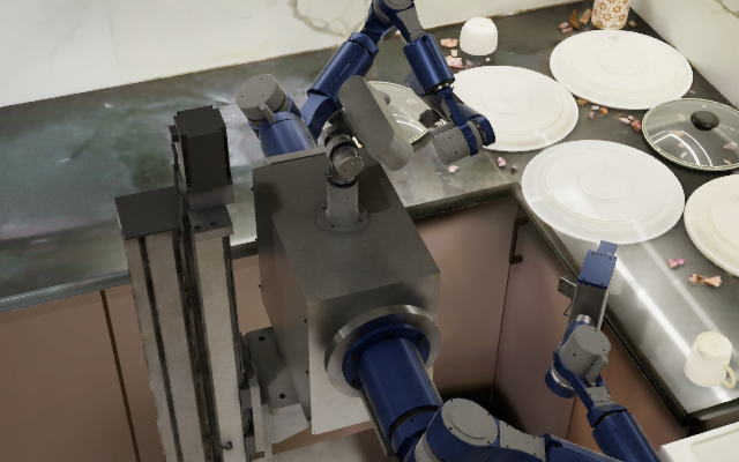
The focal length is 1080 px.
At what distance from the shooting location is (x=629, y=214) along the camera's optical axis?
198.0 cm

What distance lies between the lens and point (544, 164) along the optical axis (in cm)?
209.3

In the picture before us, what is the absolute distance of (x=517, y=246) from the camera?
2186 mm

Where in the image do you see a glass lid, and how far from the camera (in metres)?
(700, 125), 2.143 metres

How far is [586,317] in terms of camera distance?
1.57 m

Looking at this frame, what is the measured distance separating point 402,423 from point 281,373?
35.6cm

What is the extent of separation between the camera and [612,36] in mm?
2433

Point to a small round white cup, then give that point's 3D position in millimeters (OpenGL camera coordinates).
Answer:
(482, 36), at (249, 430, -2376)

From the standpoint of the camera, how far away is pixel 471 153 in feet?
5.97

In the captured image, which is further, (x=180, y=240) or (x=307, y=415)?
(x=307, y=415)

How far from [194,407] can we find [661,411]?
76.8 centimetres

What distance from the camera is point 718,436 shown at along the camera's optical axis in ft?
5.39

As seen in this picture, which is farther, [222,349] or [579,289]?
[579,289]

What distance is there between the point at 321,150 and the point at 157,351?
0.38 meters

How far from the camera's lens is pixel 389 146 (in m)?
1.29

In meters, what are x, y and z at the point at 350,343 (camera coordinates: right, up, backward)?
(-0.024, -0.141, -1.345)

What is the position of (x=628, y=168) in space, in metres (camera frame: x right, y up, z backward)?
(0.501, 0.122, -2.080)

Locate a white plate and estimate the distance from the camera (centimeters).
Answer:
[597,199], 201.1 centimeters

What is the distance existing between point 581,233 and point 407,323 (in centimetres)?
69.9

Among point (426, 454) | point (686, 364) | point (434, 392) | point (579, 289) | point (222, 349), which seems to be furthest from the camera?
point (686, 364)
